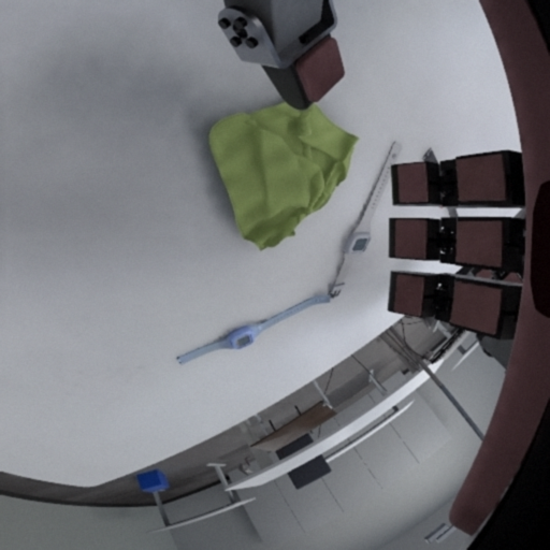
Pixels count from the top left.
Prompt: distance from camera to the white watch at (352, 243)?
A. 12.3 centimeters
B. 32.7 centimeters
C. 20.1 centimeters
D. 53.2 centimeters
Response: B

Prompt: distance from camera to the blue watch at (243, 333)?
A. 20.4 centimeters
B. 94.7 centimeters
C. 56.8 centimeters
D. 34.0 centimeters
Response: D

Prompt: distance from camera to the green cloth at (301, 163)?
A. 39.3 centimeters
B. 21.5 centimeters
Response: B

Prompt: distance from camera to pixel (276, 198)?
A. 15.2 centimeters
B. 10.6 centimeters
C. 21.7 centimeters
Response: C

